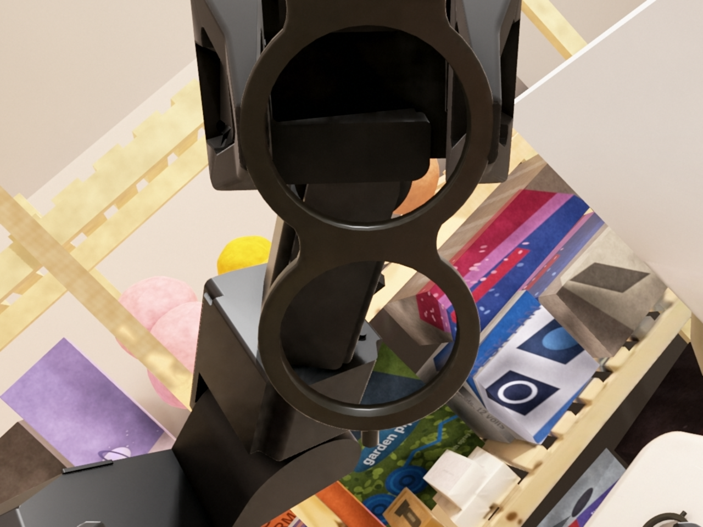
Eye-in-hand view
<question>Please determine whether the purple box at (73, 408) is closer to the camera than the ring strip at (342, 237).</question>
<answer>No</answer>
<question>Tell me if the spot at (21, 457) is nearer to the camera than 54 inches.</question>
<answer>Yes</answer>
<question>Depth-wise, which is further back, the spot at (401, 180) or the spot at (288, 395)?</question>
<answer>My answer is the spot at (401, 180).</answer>
